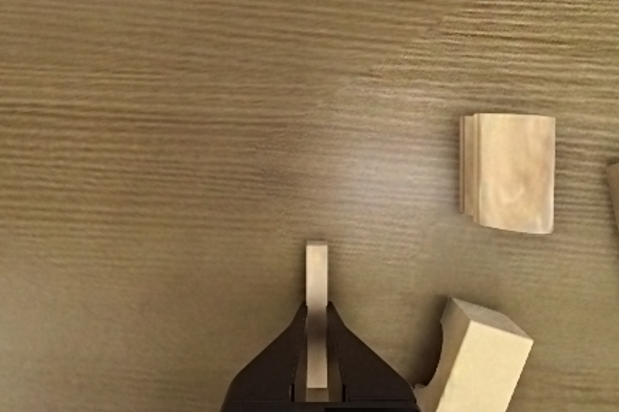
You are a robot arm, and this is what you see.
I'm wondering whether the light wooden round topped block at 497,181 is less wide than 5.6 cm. Yep
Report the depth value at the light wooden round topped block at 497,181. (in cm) 17.7 cm
